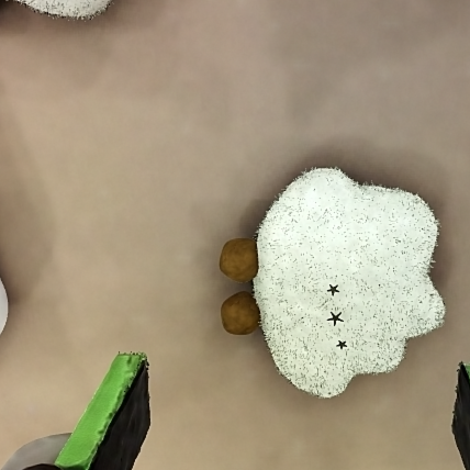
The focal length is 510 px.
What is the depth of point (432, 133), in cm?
21.8
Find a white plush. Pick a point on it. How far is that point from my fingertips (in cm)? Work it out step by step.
Where the fingertips would meet: pixel (303, 362), depth ≈ 15.3 cm
White plush: pixel (321, 334), depth ≈ 21.1 cm
Ahead = object depth − fingertip depth = 21.1 − 15.3 = 5.8 cm
Right of the fingertips ≈ 0.8 cm
Down from the fingertips ≈ 0.6 cm
Distance = √(ahead² + right² + down²) = √(5.8² + 0.8² + 0.6²) = 5.9 cm
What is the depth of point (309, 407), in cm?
26.7
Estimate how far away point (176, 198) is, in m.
0.23
